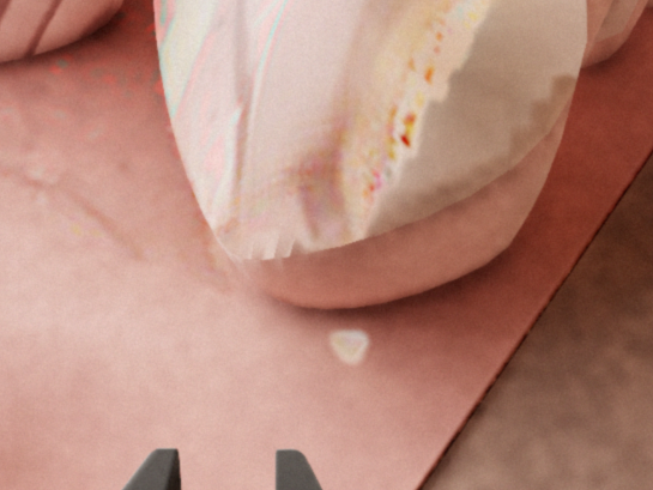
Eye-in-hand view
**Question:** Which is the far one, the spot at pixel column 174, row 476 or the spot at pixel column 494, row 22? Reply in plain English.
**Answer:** The farther one is the spot at pixel column 494, row 22.

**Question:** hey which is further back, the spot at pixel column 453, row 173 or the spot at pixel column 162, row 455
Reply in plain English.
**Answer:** The spot at pixel column 453, row 173 is deeper.

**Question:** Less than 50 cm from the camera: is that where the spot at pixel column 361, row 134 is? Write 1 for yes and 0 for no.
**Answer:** 1

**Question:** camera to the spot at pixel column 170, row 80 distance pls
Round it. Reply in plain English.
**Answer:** Around 41 cm.

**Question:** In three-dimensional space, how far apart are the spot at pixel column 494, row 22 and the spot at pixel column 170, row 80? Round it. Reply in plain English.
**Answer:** Approximately 15 cm.

